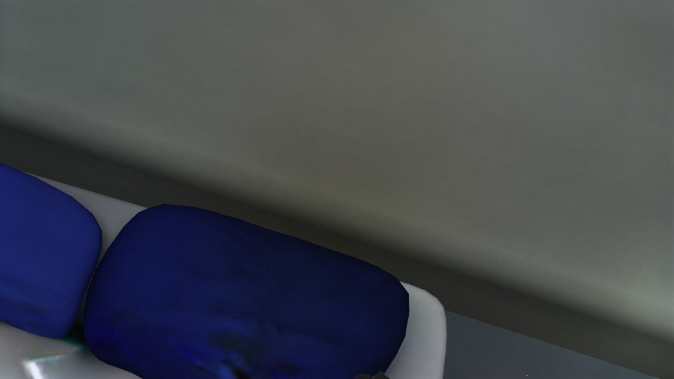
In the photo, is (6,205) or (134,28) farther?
(134,28)

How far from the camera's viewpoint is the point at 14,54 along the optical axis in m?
2.685

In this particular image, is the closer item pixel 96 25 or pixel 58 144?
pixel 96 25

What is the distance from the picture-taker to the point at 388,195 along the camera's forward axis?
111.17 inches

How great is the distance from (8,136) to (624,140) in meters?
0.779

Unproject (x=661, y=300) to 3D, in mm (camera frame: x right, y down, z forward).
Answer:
(427, 146, 2937)

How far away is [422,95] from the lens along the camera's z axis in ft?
8.655

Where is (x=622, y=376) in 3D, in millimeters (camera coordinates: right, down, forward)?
(394, 259, 3085)

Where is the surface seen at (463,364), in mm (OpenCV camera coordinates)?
(169, 235, 3002)

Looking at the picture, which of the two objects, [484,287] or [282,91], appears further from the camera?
[484,287]

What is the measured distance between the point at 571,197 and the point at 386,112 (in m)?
0.269

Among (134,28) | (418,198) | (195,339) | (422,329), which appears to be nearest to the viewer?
(195,339)

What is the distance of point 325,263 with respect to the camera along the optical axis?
2.006m

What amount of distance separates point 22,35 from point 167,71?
0.176m

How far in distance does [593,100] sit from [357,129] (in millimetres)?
298

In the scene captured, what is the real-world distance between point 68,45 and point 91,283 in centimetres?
70.3

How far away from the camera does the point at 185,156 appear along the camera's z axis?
9.234ft

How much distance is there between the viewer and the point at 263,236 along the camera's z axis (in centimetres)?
201.5

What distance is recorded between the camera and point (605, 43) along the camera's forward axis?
2.508 m

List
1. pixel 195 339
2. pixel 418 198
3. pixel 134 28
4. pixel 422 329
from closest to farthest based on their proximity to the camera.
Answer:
1. pixel 195 339
2. pixel 422 329
3. pixel 134 28
4. pixel 418 198

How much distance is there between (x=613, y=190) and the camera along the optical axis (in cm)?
274.4

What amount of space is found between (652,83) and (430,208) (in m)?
0.395

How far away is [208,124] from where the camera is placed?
9.018 ft
